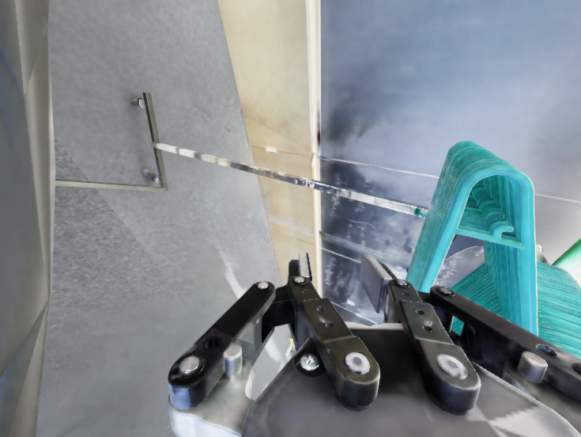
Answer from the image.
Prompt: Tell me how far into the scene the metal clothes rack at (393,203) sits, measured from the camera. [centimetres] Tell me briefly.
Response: About 63.9 centimetres from the camera.

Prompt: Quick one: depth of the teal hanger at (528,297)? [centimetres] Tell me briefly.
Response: 19.8 centimetres, roughly.

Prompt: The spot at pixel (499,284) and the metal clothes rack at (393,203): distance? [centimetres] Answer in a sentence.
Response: They're about 35.7 centimetres apart.

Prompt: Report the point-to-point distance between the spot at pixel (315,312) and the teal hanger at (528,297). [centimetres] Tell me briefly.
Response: Just about 23.6 centimetres.

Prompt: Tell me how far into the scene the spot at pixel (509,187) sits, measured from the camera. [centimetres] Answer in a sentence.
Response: It's about 20.0 centimetres away.

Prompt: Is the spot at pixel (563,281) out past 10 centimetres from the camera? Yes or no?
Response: yes

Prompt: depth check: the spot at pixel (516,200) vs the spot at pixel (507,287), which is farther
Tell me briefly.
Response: The spot at pixel (507,287), I'd say.

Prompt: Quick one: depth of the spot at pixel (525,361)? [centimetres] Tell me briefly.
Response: About 7.3 centimetres.

